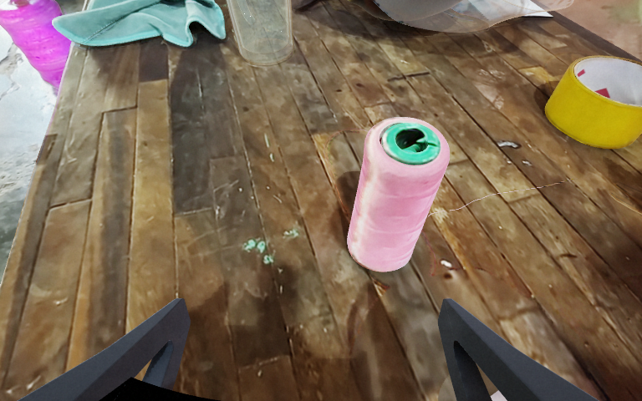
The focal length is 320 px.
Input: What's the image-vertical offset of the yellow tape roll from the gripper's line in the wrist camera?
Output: Up: 1.6 inches
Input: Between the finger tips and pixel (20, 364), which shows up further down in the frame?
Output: Pixel (20, 364)
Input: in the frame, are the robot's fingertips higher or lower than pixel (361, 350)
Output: Higher
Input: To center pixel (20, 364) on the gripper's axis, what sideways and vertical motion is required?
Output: Left: 7.7 inches, then down: 3.9 inches
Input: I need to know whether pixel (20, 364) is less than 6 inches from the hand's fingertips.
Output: Nope
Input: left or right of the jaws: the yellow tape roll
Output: Right
